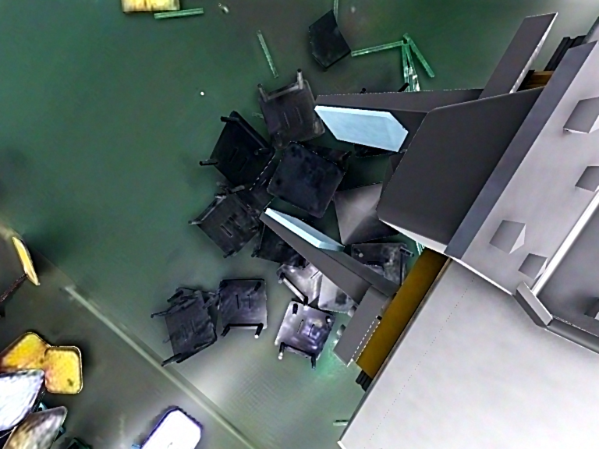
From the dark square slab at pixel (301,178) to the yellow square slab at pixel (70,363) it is 25.4cm.
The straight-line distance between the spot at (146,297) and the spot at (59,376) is 10.0cm.
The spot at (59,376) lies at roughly 16.9cm from the camera.
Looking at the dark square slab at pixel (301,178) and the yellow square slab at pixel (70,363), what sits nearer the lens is the dark square slab.
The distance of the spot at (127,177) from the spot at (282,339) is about 19.1cm.
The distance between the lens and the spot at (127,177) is 16.3cm.
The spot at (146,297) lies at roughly 17.3cm from the camera.
